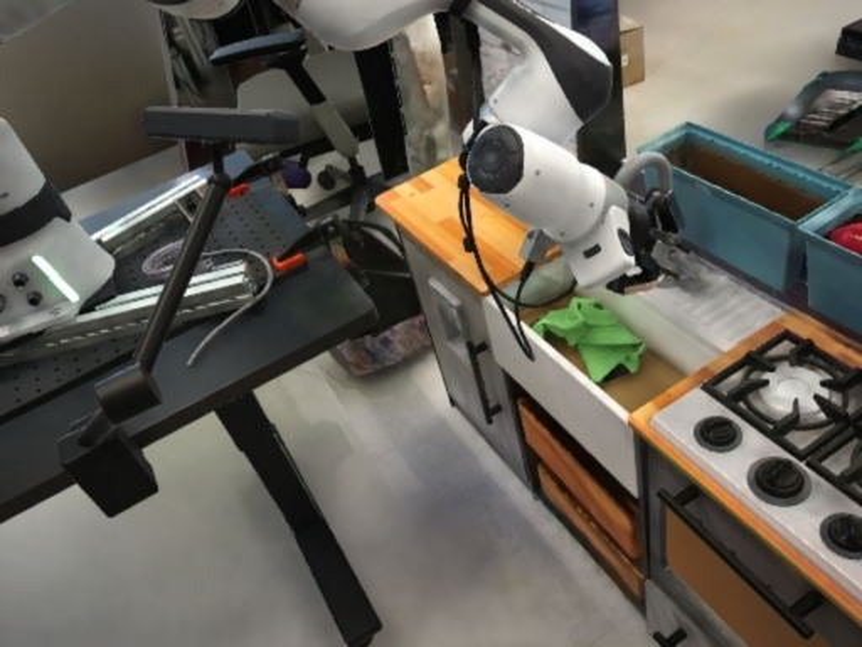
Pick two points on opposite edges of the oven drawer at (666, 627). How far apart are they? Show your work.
Physical span ≈ 6.1 cm
Edges: (655, 639), (683, 611)
Apparent span = √((683 - 655)² + (639 - 611)²) = 40 px
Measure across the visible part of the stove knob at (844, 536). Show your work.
Physical span ≈ 3.3 cm
Edges: (844, 515), (844, 550)
Apparent span = 550 - 515 = 35 px
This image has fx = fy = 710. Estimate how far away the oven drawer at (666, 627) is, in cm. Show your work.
Distance from the camera = focal length · physical span / apparent span = 710 · 6.1 / 40 = 108.3 cm
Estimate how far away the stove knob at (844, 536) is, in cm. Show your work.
Distance from the camera = focal length · physical span / apparent span = 710 · 3.3 / 35 = 66.9 cm
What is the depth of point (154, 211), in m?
1.083
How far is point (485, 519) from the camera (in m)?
1.455
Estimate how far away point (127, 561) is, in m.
1.580
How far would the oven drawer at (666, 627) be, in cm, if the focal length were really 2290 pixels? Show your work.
Distance from the camera = focal length · physical span / apparent span = 2290 · 6.1 / 40 = 349.2 cm
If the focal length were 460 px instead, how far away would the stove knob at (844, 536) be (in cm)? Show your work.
Distance from the camera = focal length · physical span / apparent span = 460 · 3.3 / 35 = 43.4 cm
